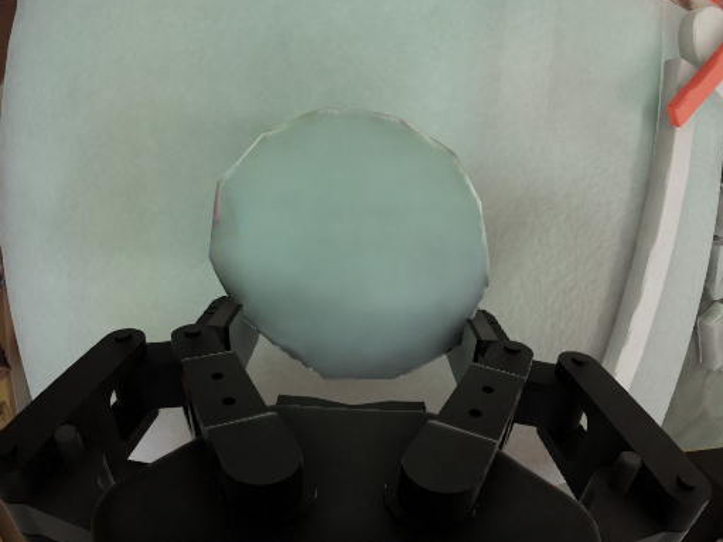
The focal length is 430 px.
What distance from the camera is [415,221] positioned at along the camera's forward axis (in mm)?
122

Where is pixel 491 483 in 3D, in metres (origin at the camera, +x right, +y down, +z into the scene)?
(0.022, 0.035, 0.064)

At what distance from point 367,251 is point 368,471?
70 mm

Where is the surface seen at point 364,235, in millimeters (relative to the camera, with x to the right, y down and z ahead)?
(1, -10, 123)

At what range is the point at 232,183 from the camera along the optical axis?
11.9 centimetres

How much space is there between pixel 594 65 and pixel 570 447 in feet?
0.781

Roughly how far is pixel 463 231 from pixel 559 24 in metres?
0.195

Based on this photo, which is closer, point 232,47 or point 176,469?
point 176,469

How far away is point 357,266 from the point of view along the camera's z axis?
12.5 centimetres

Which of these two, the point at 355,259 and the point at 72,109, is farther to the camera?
the point at 72,109

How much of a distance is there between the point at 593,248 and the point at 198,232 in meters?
0.242

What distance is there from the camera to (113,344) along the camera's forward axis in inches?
3.77

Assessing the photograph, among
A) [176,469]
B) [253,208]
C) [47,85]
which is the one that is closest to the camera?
[176,469]

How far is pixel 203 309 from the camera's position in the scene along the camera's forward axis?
0.238m

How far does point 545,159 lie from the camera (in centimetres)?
23.7

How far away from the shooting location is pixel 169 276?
0.762ft

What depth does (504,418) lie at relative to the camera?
2.84 inches
